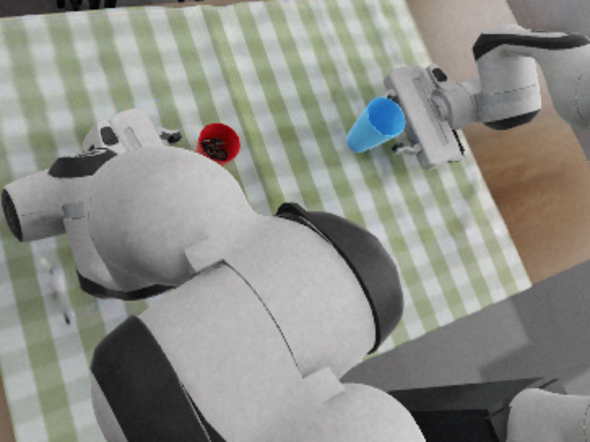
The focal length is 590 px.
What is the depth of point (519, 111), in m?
1.032
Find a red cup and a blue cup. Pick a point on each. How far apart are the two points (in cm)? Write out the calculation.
Red cup: at (223, 130), depth ≈ 94.4 cm
Blue cup: at (376, 125), depth ≈ 109.3 cm
Offset in the image plane ≈ 26.9 cm
Depth offset = 109.3 - 94.4 = 14.9 cm
Straight-line distance = √(offset in the image plane² + depth offset²) = √(26.9² + 14.9²) = 30.8 cm
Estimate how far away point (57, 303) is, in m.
0.826
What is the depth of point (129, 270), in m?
0.431
